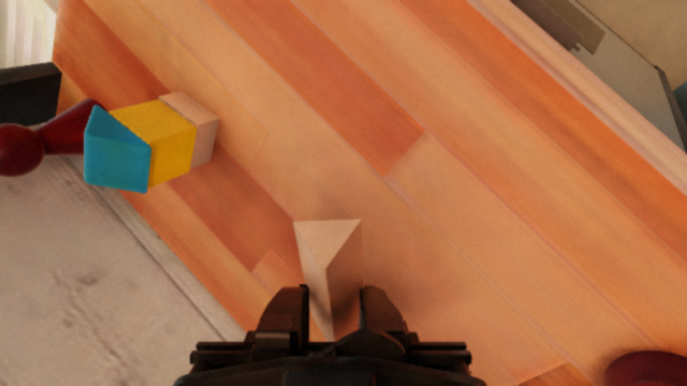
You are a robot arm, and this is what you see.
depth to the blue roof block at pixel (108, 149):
7.7 in
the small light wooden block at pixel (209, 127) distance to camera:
9.1 in
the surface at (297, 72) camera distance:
7.8 in
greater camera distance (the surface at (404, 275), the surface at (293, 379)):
The surface at (404, 275)
